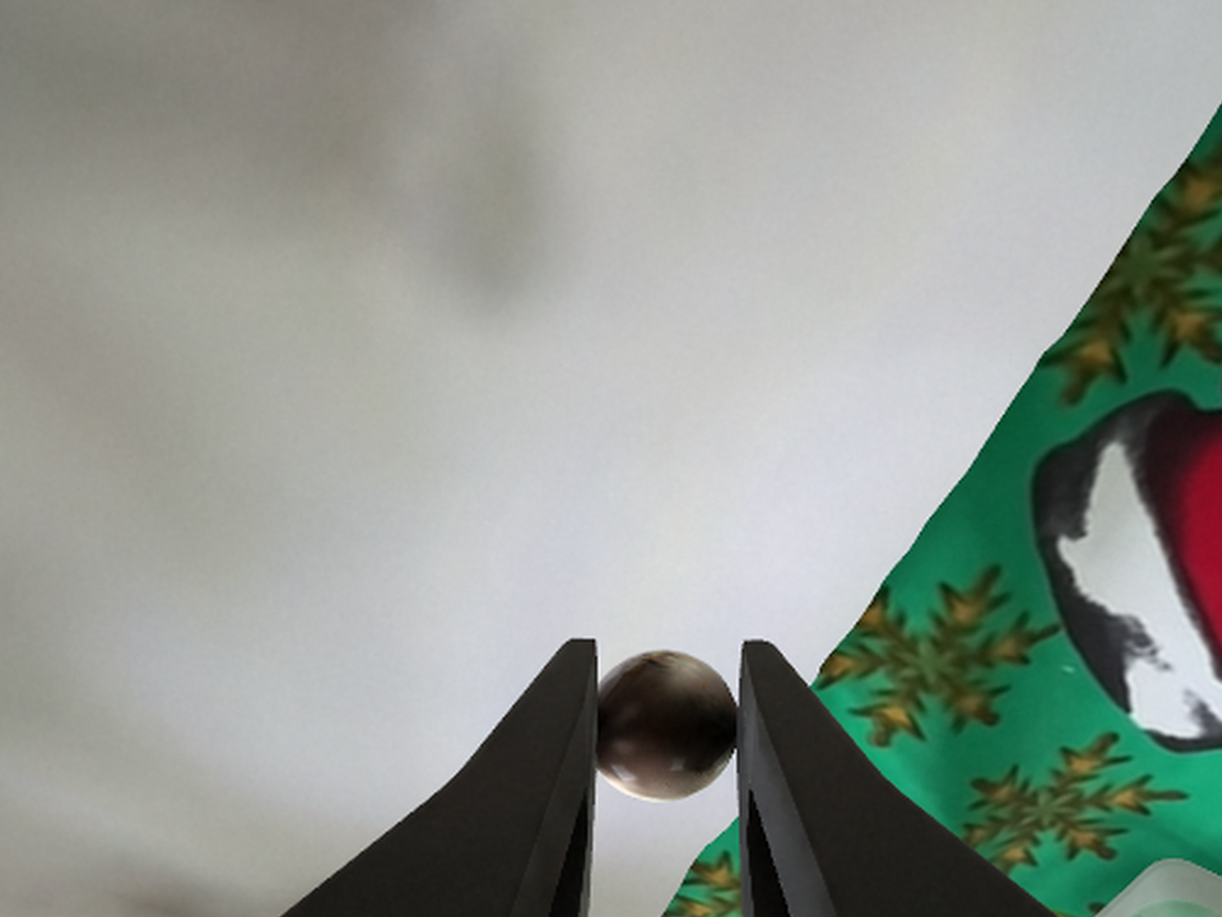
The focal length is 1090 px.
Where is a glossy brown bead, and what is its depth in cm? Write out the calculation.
Pixel: (676, 737)
Opposite edges: (665, 649), (665, 801)
Apparent size = 801 - 649 = 152 px
Actual size ≈ 1.6 cm
Distance = focal length · actual size / apparent size = 1090 · 1.6 / 152 = 11.5 cm
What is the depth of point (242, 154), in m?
0.145
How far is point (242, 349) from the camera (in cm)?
16.1
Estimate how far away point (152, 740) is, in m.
0.202
